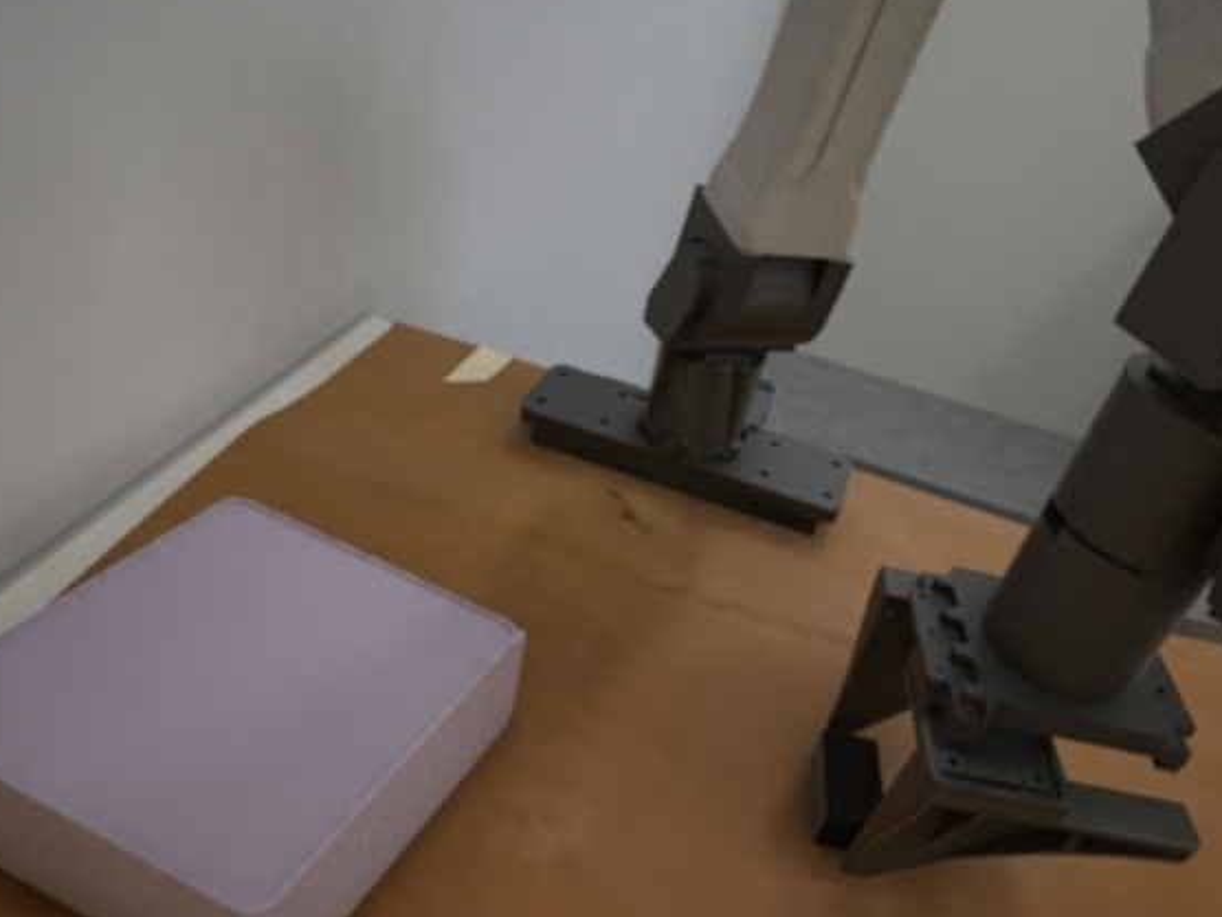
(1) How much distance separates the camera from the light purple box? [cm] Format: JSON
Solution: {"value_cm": 30.9}
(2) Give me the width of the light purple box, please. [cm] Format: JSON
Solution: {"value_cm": 15.1}
